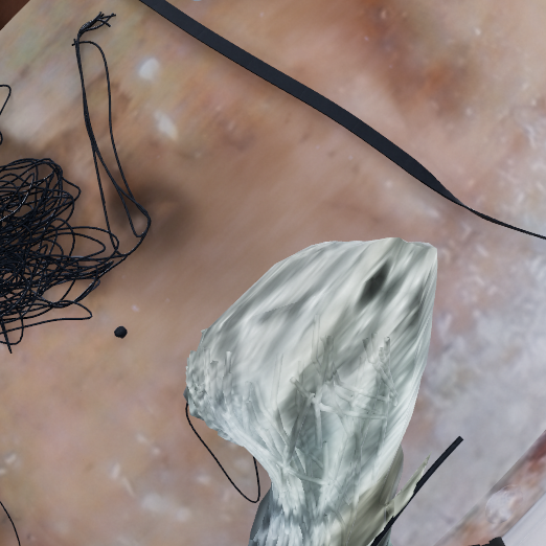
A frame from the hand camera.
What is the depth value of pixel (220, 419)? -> Roughly 5 inches.
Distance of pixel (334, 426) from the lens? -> Roughly 5 inches.
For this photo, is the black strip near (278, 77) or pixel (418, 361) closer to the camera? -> Pixel (418, 361).
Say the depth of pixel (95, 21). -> Roughly 12 inches.
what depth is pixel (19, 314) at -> Roughly 12 inches.
